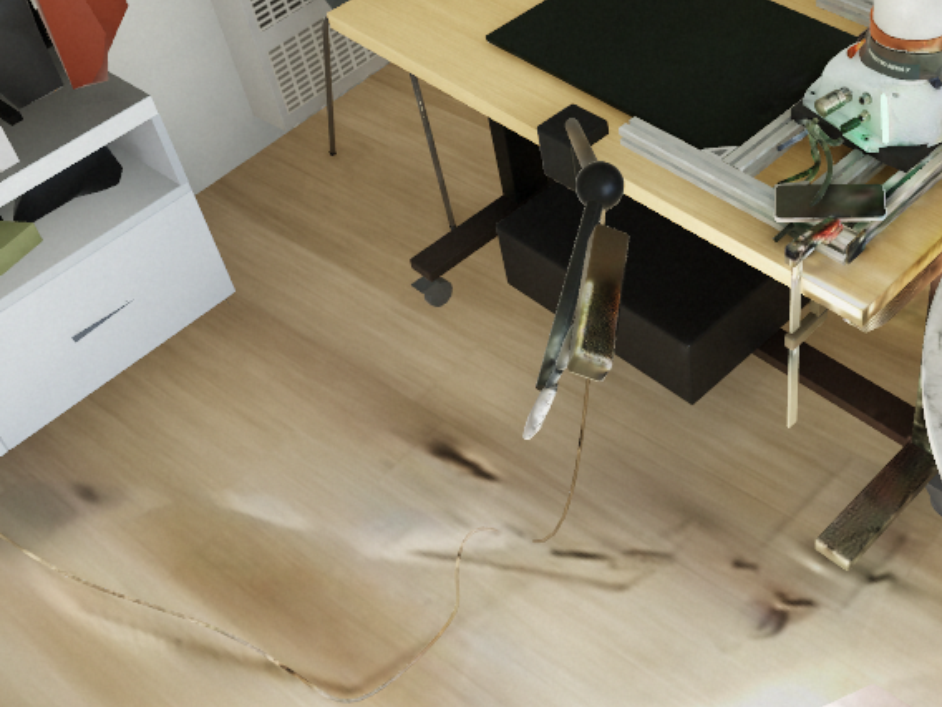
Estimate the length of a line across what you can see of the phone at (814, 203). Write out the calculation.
Actual size ≈ 14.6 cm
Endpoints: (774, 203), (885, 203)
Apparent size = 885 - 774 = 111 px
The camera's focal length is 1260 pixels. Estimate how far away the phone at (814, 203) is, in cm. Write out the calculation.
Depth = focal length * actual size / apparent size = 1260 * 14.6 / 111 = 165.7 cm
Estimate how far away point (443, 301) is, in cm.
269.5
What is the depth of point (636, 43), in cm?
204.0
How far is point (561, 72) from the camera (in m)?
1.999
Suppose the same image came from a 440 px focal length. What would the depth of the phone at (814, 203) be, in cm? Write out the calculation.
Depth = focal length * actual size / apparent size = 440 * 14.6 / 111 = 57.9 cm
